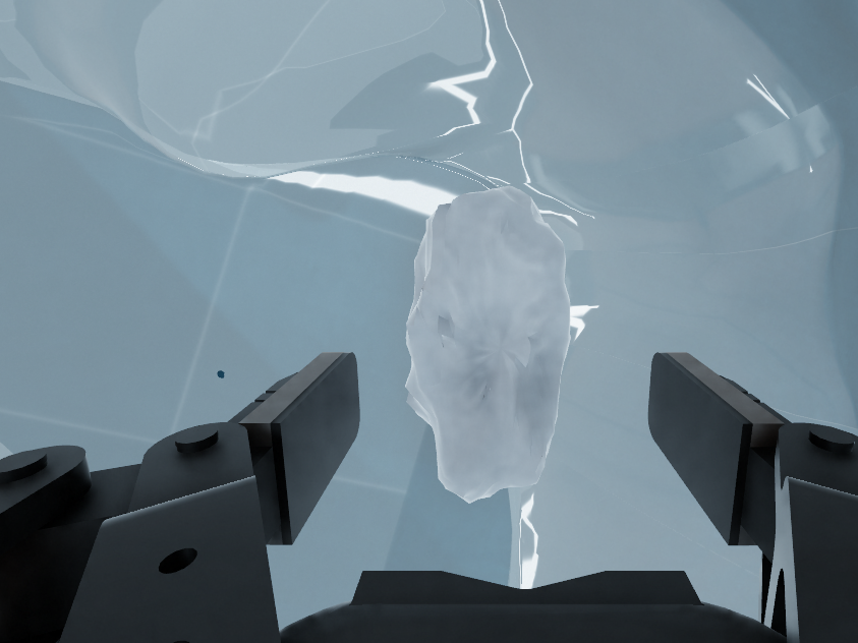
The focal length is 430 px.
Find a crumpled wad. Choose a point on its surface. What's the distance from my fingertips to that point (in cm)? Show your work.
Where the fingertips would meet: pixel (504, 388), depth ≈ 10.7 cm
Crumpled wad: pixel (475, 371), depth ≈ 11.7 cm
Ahead = object depth - fingertip depth = 11.7 - 10.7 = 1.0 cm
Right of the fingertips ≈ -0.7 cm
Down from the fingertips ≈ -0.2 cm
Total distance = √(ahead² + right² + down²) = √(1.0² + (-0.7)² + (-0.2)²) = 1.2 cm
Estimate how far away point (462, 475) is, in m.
0.115
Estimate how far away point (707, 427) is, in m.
0.078
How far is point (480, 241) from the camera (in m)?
0.117
